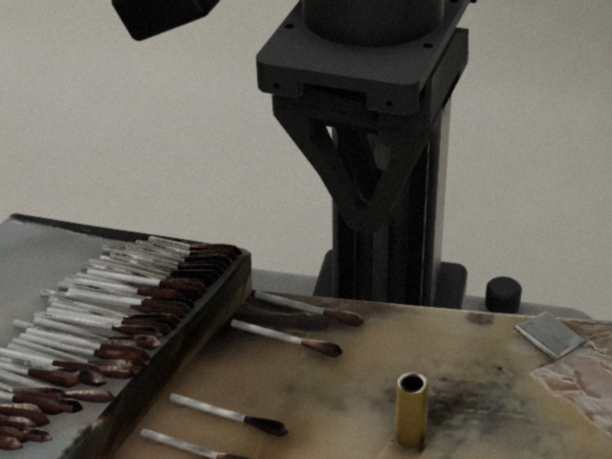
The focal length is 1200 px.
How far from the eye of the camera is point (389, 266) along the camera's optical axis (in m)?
1.20

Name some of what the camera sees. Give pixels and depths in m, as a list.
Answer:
- brown-tipped stick (341, 315): 0.570 m

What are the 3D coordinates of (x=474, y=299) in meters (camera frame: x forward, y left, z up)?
(1.396, -0.196, -0.082)

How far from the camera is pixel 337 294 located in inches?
48.57

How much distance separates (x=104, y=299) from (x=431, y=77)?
19.1 centimetres

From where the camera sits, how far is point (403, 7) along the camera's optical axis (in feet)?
1.49

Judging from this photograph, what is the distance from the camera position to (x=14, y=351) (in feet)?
1.70

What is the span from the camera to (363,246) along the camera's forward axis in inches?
46.80

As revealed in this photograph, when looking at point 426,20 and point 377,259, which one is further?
point 377,259

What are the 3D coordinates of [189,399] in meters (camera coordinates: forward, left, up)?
(0.526, 0.051, -0.075)

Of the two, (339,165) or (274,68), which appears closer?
(274,68)

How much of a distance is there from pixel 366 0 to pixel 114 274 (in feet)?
0.63

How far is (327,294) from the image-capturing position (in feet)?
4.18

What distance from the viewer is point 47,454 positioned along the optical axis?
0.47 metres

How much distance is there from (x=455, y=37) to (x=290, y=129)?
0.259ft

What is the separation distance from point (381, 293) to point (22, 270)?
2.189 feet

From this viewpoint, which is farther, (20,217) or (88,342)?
(20,217)

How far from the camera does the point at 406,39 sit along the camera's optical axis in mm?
463
